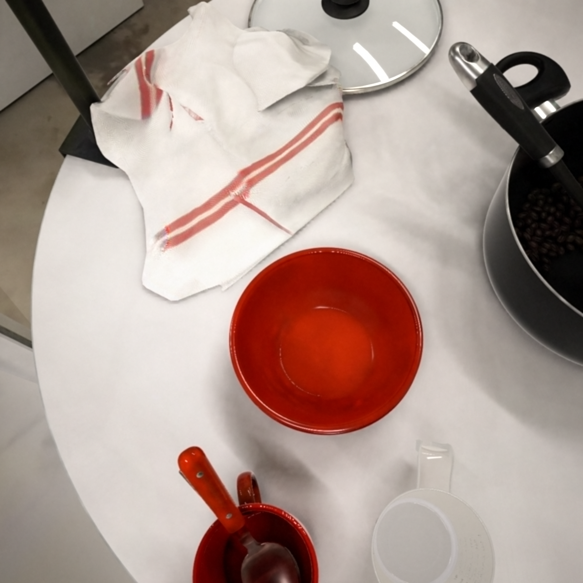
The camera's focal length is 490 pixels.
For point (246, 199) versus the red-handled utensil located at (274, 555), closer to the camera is the red-handled utensil located at (274, 555).
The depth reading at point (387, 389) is 418mm.
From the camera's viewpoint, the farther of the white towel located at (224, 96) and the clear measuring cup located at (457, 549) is the white towel.
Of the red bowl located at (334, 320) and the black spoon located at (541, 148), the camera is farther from the red bowl.
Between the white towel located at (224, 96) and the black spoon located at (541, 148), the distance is 334mm.
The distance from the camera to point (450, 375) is 462mm.
